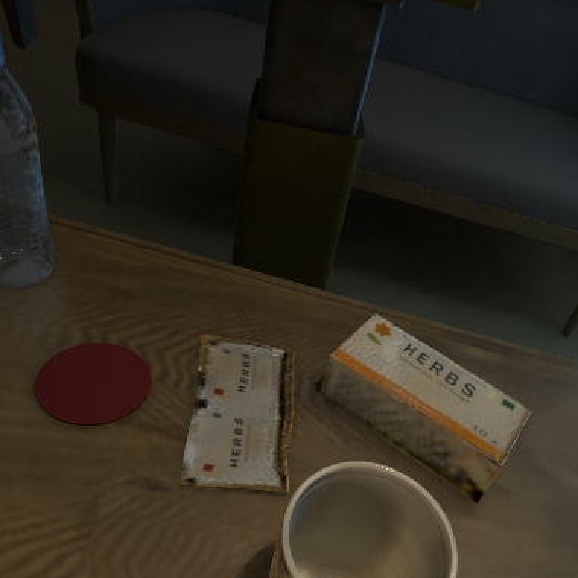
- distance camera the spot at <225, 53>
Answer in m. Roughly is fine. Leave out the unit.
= 1.76
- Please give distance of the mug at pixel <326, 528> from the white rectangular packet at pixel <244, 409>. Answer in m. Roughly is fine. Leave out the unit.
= 0.16
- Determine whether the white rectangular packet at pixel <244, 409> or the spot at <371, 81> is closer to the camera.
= white rectangular packet at pixel <244, 409>
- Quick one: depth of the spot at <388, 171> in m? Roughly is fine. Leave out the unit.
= 1.56
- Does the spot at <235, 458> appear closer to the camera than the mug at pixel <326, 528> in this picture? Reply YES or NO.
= NO.
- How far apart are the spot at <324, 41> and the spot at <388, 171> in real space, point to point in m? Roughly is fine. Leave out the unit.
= 0.93
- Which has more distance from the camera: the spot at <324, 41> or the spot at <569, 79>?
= spot at <569, 79>
